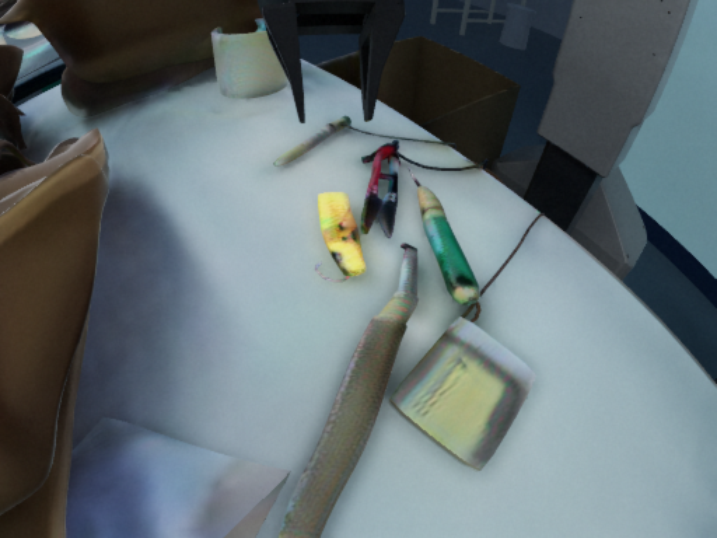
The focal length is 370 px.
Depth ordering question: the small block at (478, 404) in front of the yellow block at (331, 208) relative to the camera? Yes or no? yes
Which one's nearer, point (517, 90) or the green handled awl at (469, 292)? Of point (517, 90) and the green handled awl at (469, 292), the one in front from the camera's view is the green handled awl at (469, 292).
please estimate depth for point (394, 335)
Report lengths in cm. From the look of it, point (394, 335) is 19.3 centimetres from the camera.
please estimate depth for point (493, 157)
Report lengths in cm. In this image, the depth of point (493, 157) is roughly 98.7 centimetres.
